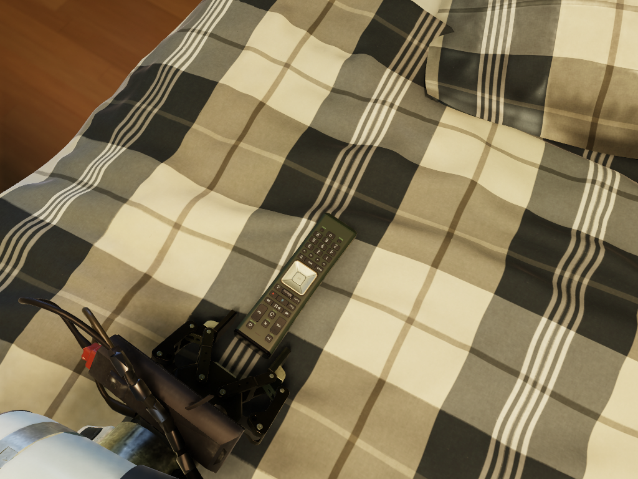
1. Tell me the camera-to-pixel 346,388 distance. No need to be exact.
58cm
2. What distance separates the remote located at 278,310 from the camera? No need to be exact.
58cm
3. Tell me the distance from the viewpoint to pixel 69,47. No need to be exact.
149cm
